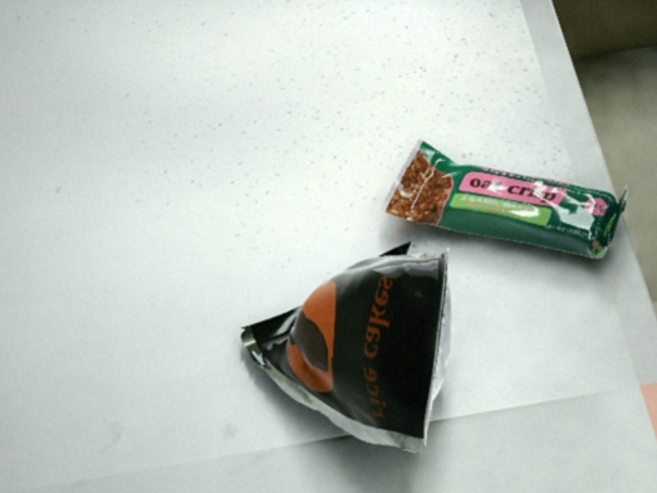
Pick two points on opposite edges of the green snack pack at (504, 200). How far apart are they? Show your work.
Real size ≈ 12.7 cm
Edges: (398, 176), (616, 226)
Apparent size = √((616 - 398)² + (226 - 176)²) = 224 px
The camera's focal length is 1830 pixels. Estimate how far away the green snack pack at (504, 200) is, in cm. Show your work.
Depth = focal length × real size / apparent size = 1830 × 12.7 / 224 = 103.8 cm
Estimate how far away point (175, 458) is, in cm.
93.0
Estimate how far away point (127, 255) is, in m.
1.038
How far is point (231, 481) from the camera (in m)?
0.917
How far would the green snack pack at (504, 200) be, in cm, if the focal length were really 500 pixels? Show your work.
Depth = focal length × real size / apparent size = 500 × 12.7 / 224 = 28.3 cm
